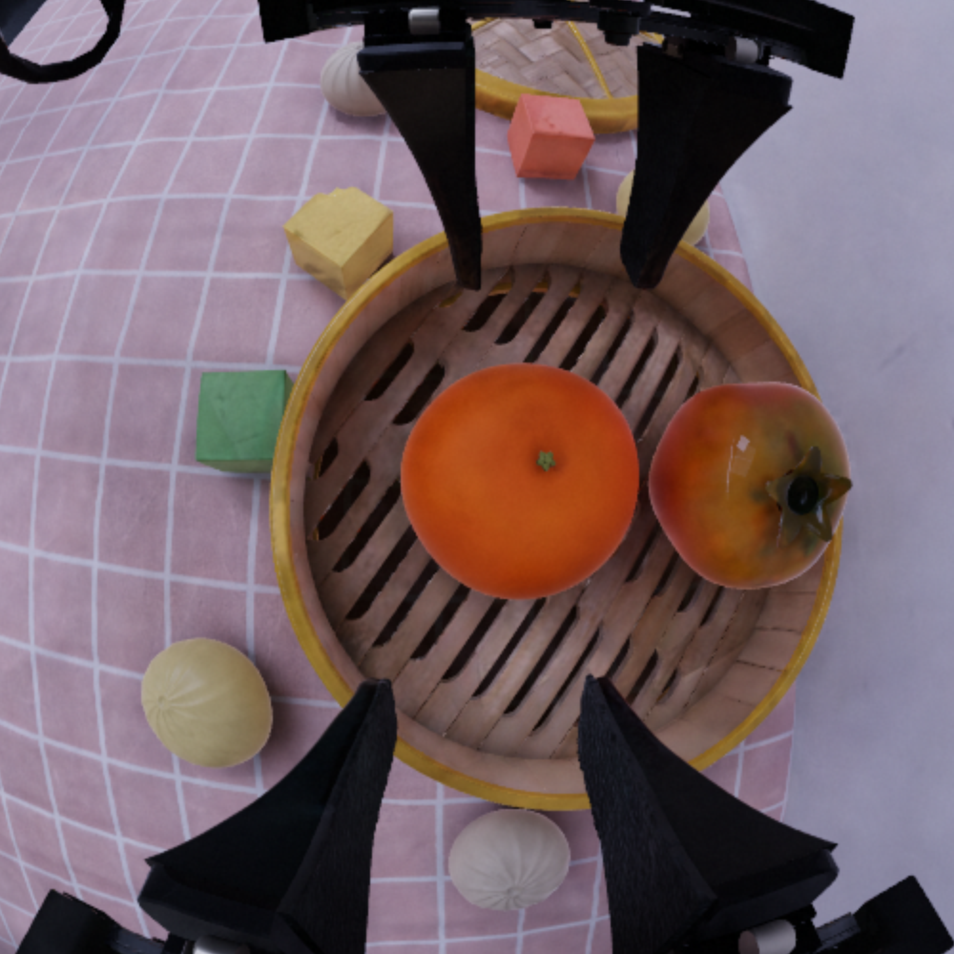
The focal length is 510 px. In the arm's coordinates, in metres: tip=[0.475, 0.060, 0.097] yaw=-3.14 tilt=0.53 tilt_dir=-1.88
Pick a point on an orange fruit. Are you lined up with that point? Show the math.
Orange fruit: pixel (506, 472)
Going straight down, the gripper lands at: (450, 646)
Offset right in the picture: about 0.007 m
Offset up in the picture: about 0.057 m
Picture right, in the arm's axes = (cos(yaw), sin(yaw)) = (cos(-3.14), sin(-3.14)) = (-1.000, -0.002)
Picture up, in the arm's axes = (-sin(yaw), cos(yaw)) = (0.002, -1.000)
Move = offset right * picture right + offset up * picture up = 0.007 * (-1.000, -0.002) + 0.057 * (0.002, -1.000) = (-0.007, -0.057) m
New position = tip + move = (0.475, 0.060) + (-0.007, -0.057) = (0.468, 0.003) m
Length of the move = sqrt((-0.007)^2 + (-0.057)^2) = 0.057 m
Lined up (within 0.02 m)? 0.057 >= 0.02, so no
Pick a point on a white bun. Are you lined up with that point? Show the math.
White bun: pixel (519, 865)
Going straight down, the gripper lands at: (450, 646)
Offset right in the picture: about 0.025 m
Offset up in the picture: about -0.095 m
Picture right, in the arm's axes = (cos(yaw), sin(yaw)) = (cos(-3.14), sin(-3.14)) = (-1.000, -0.002)
Picture up, in the arm's axes = (-sin(yaw), cos(yaw)) = (0.002, -1.000)
Move = offset right * picture right + offset up * picture up = 0.025 * (-1.000, -0.002) + (-0.095) * (0.002, -1.000) = (-0.025, 0.095) m
New position = tip + move = (0.475, 0.060) + (-0.025, 0.095) = (0.450, 0.155) m
Length of the move = sqrt((-0.025)^2 + 0.095^2) = 0.098 m
Lined up (within 0.02 m)? 0.098 >= 0.02, so no
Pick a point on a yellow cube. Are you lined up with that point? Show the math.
Yellow cube: pixel (340, 258)
Going straight down, the gripper lands at: (450, 646)
Offset right in the picture: about -0.048 m
Offset up in the picture: about 0.147 m
Picture right, in the arm's axes = (cos(yaw), sin(yaw)) = (cos(-3.14), sin(-3.14)) = (-1.000, -0.002)
Picture up, in the arm's axes = (-sin(yaw), cos(yaw)) = (0.002, -1.000)
Move = offset right * picture right + offset up * picture up = -0.048 * (-1.000, -0.002) + 0.147 * (0.002, -1.000) = (0.048, -0.147) m
New position = tip + move = (0.475, 0.060) + (0.048, -0.147) = (0.523, -0.087) m
Length of the move = sqrt(0.048^2 + (-0.147)^2) = 0.155 m
Lined up (within 0.02 m)? 0.155 >= 0.02, so no
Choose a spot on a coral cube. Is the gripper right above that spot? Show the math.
Coral cube: pixel (548, 123)
Going straight down, the gripper lands at: (450, 646)
Offset right in the picture: about 0.046 m
Offset up in the picture: about 0.244 m
Picture right, in the arm's axes = (cos(yaw), sin(yaw)) = (cos(-3.14), sin(-3.14)) = (-1.000, -0.002)
Picture up, in the arm's axes = (-sin(yaw), cos(yaw)) = (0.002, -1.000)
Move = offset right * picture right + offset up * picture up = 0.046 * (-1.000, -0.002) + 0.244 * (0.002, -1.000) = (-0.046, -0.244) m
New position = tip + move = (0.475, 0.060) + (-0.046, -0.244) = (0.429, -0.184) m
Length of the move = sqrt((-0.046)^2 + (-0.244)^2) = 0.248 m
Lined up (within 0.02 m)? 0.248 >= 0.02, so no
